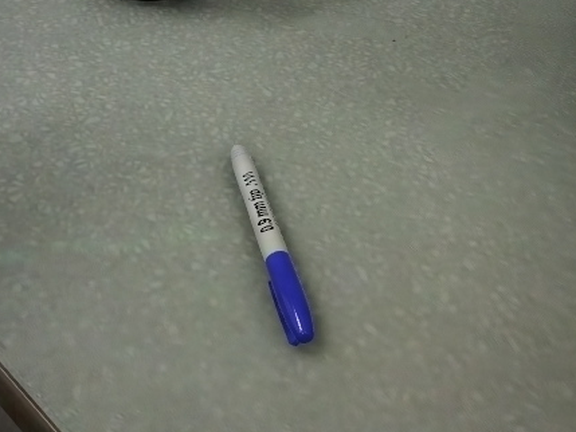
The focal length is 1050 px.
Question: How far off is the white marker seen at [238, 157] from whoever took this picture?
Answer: Approximately 54.8 centimetres.

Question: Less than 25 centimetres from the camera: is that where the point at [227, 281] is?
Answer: no

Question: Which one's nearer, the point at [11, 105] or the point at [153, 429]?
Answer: The point at [153, 429] is closer to the camera.

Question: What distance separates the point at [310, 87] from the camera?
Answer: I'd estimate 62.5 centimetres.

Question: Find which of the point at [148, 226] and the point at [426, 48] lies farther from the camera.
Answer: The point at [426, 48] is deeper.

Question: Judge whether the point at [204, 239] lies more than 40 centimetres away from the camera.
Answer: yes

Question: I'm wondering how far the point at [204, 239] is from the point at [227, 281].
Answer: ~3.0 centimetres

